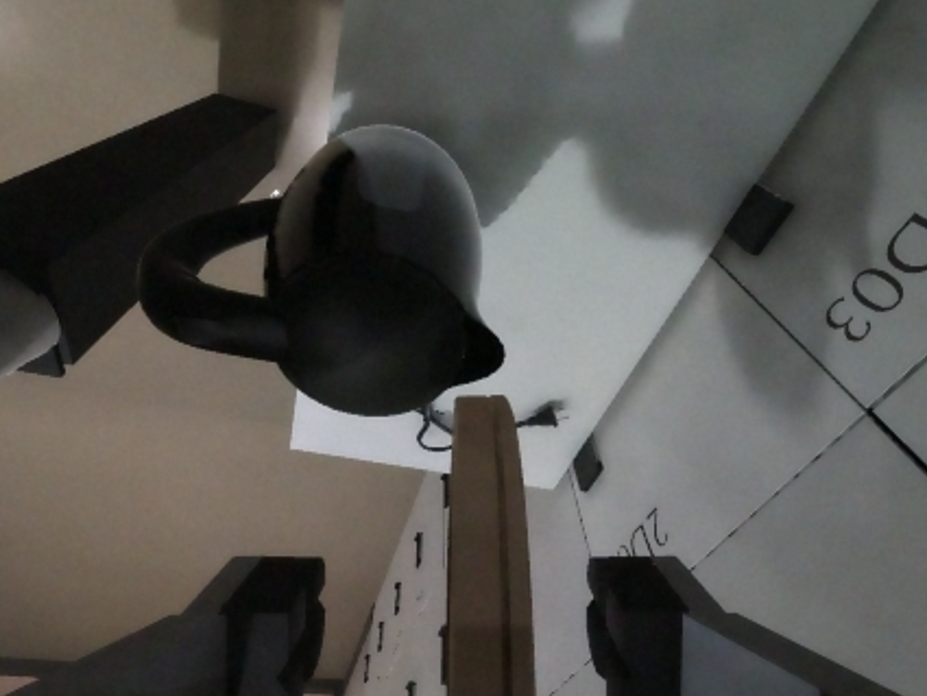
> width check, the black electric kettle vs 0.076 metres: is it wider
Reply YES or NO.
YES.
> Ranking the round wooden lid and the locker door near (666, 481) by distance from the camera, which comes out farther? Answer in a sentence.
Of the round wooden lid and the locker door near (666, 481), the more distant from the viewpoint is the locker door.
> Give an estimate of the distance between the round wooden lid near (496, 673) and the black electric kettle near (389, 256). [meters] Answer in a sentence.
The vector from the round wooden lid near (496, 673) to the black electric kettle near (389, 256) has a length of 0.178 metres.
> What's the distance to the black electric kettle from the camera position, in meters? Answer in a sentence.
The camera sees the black electric kettle at a depth of 0.232 metres.
